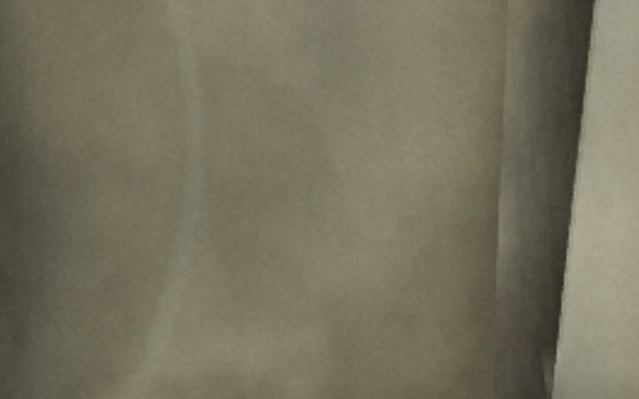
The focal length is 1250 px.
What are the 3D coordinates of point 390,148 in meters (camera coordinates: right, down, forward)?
(0.007, -0.005, 0.116)

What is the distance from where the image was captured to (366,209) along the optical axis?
11.7 centimetres

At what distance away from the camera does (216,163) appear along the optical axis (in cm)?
11.8

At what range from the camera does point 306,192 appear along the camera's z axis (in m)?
0.12

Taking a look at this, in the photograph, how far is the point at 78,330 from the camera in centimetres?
12.3

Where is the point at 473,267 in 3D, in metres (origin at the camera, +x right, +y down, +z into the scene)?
(0.014, 0.006, 0.117)

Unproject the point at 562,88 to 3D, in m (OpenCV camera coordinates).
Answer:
(0.022, -0.010, 0.112)

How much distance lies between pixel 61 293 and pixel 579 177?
53mm

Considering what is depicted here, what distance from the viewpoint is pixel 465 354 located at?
0.389 ft

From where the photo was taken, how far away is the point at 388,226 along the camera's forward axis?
11.7 cm

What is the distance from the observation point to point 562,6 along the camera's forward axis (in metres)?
0.11

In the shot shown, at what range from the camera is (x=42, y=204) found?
0.12 m

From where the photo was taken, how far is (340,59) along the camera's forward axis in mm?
115
